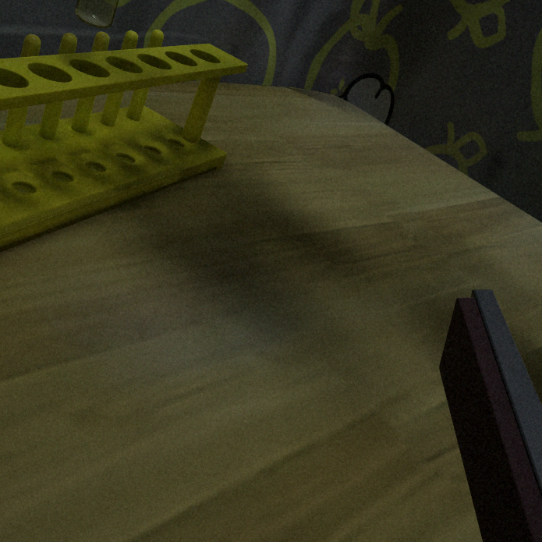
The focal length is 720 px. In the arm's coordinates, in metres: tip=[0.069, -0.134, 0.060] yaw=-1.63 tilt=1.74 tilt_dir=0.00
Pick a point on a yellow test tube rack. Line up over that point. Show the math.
Yellow test tube rack: pixel (108, 149)
Going straight down, the gripper lands: below the image
Gap right in the image ≈ -0.048 m
Gap up in the image ≈ 0.340 m
Image right, in the arm's axes = (cos(yaw), sin(yaw)) = (cos(-1.63), sin(-1.63)) = (-0.059, -0.998)
Image up, in the arm's axes = (-sin(yaw), cos(yaw)) = (0.998, -0.059)
Move = gap right × image right + gap up × image up = -0.048 × (-0.059, -0.998) + 0.340 × (0.998, -0.059) = (0.342, 0.028) m
Target = tip + move = (0.069, -0.134) + (0.342, 0.028) = (0.411, -0.106) m
Length of the move = √(0.342² + 0.028²) = 0.343 m
Lined up before the move (within 0.02 m)? 0.343 ≥ 0.02, so no
